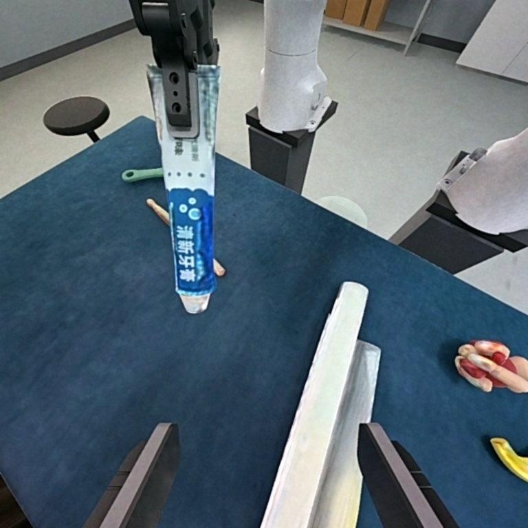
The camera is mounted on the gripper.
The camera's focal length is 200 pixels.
1. Tell me whether the hand should shift up or down, as the wrist camera sees it, to point at the yellow banana at (522, 469).
down
2. Tell me whether the hand should shift up or down, as the wrist camera sees it, to point at the spot at (323, 218).
up
3. Tell me whether the hand should shift up or down, as the wrist camera sees it, to point at the spot at (196, 480).
down
4. Tell me whether the hand should shift up or down, as the wrist camera sees it, to point at the spot at (261, 213).
up
5. Is the yellow banana at (522, 469) sitting left or right of the fingertips?
right
6. Would moving the gripper 260 mm in its pointing direction leave it still before the yellow banana at (522, 469)? Return a boolean.
false
7. is the spot at (196, 480) left of the jaws
Return a boolean.
true
8. Which way is the spot at (323, 218) from the gripper, left or right?
right
